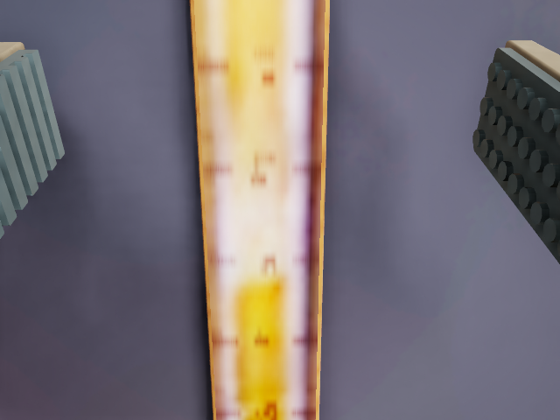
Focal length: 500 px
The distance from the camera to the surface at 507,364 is 0.155 metres.
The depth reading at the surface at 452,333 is 0.151 metres.
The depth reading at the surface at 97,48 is 0.124 metres.
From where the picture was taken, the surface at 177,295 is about 0.146 metres away.
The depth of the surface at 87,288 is 0.144 metres.
